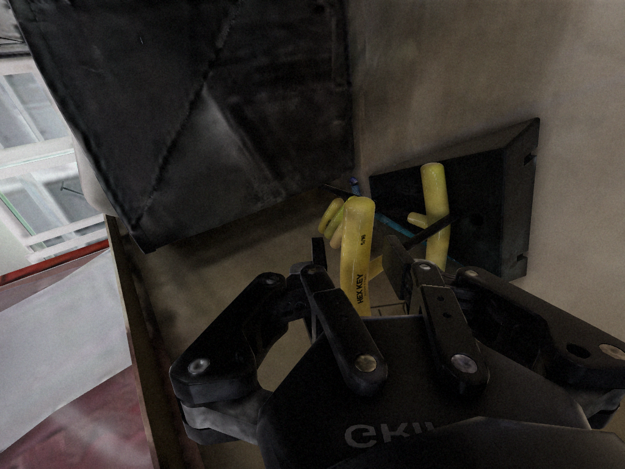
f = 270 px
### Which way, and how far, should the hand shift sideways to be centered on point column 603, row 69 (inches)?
6.9 inches right

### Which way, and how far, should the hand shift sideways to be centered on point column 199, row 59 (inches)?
5.2 inches left

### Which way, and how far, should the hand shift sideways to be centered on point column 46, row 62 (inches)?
9.3 inches left

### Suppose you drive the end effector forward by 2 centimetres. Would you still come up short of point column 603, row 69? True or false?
true

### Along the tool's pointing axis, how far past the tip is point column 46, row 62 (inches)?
4.4 inches

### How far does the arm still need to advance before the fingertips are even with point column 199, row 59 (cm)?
16.9 centimetres

